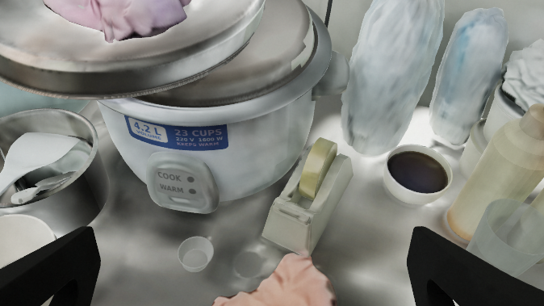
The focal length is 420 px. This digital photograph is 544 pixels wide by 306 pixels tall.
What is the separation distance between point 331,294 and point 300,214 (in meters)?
0.118

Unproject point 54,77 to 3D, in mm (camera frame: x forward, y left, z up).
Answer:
(455, 237, 82)

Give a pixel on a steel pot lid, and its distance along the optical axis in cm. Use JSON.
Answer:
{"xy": [19, 21], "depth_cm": 48.7}

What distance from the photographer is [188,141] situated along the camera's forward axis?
53.8 centimetres

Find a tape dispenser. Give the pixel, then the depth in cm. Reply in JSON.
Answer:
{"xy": [330, 178], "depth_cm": 64.5}

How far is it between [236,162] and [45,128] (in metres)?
0.348

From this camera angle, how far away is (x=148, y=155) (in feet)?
1.898

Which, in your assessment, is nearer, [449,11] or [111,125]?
[111,125]

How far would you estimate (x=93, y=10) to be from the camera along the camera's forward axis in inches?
19.08

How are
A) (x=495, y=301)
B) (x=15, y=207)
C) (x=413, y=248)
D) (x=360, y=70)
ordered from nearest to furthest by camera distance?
1. (x=495, y=301)
2. (x=413, y=248)
3. (x=15, y=207)
4. (x=360, y=70)

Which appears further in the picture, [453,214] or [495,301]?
[453,214]

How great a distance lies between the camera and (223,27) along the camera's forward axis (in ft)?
1.634

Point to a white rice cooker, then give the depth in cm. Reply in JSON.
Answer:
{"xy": [221, 137], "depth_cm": 53.8}

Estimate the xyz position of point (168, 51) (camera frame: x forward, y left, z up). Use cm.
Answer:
(46.4, 11.5, 11.2)

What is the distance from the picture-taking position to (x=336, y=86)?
0.603 m

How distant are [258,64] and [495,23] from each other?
36.1 cm

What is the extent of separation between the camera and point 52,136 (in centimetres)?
68.4

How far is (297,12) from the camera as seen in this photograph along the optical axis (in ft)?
1.972

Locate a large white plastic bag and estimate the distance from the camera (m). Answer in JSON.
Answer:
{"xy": [391, 80], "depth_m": 0.628}

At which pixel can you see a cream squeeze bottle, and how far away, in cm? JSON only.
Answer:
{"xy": [537, 153], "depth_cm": 51.2}

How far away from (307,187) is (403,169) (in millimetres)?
182

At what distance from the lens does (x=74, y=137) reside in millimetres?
684
